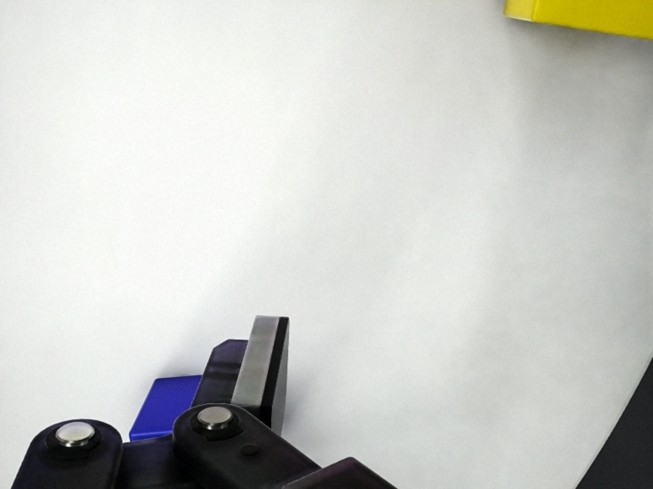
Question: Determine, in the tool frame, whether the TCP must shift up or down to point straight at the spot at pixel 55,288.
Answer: Down

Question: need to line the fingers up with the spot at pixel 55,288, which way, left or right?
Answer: Left

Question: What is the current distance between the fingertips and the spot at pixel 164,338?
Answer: 23.6 cm

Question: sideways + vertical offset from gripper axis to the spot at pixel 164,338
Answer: 11.7 cm left, 9.0 cm down

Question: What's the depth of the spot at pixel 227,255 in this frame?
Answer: 36.3 cm

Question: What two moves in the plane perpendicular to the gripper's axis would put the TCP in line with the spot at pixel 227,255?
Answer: 8.5 cm left, 4.8 cm down

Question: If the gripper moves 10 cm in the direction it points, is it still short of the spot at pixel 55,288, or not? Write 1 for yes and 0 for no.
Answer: 1

